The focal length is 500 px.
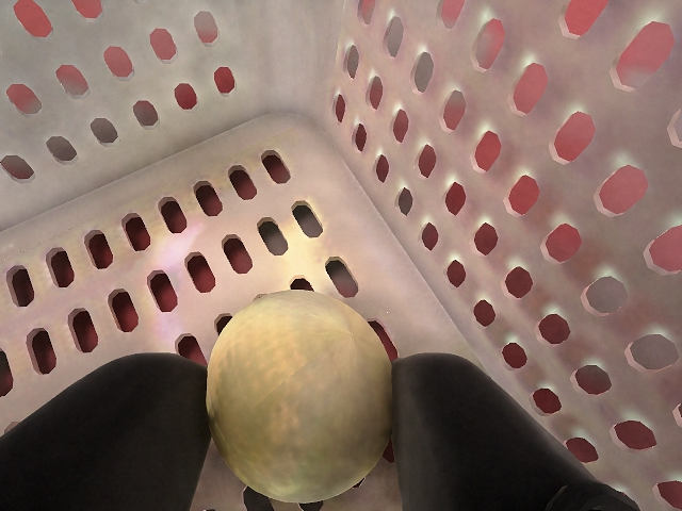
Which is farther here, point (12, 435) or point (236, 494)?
point (236, 494)

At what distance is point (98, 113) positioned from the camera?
4.12 inches

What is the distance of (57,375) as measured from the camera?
0.325ft

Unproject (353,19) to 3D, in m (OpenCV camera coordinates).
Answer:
(0.002, -0.046, 0.096)

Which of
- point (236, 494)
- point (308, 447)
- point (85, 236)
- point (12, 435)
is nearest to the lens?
point (12, 435)

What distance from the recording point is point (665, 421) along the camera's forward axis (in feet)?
0.221

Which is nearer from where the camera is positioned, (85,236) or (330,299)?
(330,299)

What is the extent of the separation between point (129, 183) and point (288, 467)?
0.258 feet

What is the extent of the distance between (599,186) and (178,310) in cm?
8.1

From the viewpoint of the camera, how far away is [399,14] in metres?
0.084

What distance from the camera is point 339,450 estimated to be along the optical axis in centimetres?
7.0

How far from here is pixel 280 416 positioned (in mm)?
69

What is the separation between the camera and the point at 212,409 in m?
0.074

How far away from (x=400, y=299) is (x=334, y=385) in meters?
0.037

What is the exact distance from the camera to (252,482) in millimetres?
71

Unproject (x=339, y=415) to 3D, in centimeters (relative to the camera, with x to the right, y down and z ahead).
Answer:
(0.0, 2.3, 7.0)

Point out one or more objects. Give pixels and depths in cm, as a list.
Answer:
- perforated plastic basket (266, 111): 12.3 cm
